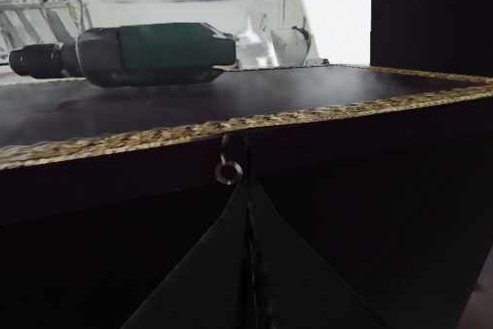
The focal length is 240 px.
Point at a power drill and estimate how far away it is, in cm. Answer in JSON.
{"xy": [142, 53], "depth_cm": 24.8}
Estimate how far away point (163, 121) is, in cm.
14.4
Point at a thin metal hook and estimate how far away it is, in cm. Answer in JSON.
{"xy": [232, 133], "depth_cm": 10.1}
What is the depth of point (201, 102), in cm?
18.8
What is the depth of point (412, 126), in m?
0.149
